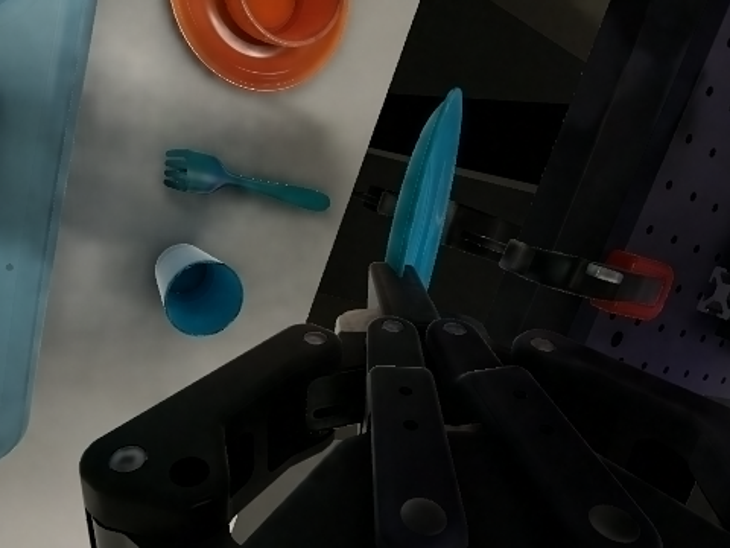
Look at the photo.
| gripper tip distance to the blue toy fork seen at [196, 177] | 17.5 cm |
| TCP advance needed to reach the orange cup seen at [324, 12] | 16.6 cm |
| sideways offset of the blue cup seen at [198, 300] from fingertips | 8.5 cm left |
| jaw tips to the blue cup seen at [198, 300] forward along the approach axis | 13.6 cm |
